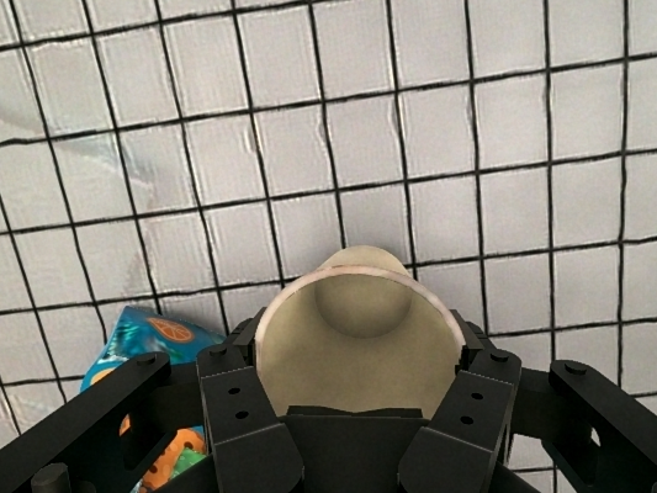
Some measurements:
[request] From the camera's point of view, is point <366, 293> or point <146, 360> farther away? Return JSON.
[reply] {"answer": "point <366, 293>"}
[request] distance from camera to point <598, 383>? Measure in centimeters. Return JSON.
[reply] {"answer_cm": 8.7}
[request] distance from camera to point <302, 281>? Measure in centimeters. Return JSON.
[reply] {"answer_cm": 11.3}
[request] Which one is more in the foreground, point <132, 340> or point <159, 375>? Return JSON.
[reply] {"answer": "point <159, 375>"}
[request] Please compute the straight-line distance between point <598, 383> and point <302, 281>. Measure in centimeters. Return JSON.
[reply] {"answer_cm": 8.4}
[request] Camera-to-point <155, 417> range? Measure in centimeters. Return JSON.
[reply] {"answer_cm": 10.2}
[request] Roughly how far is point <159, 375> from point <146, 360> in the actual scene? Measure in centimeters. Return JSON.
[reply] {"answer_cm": 0.6}
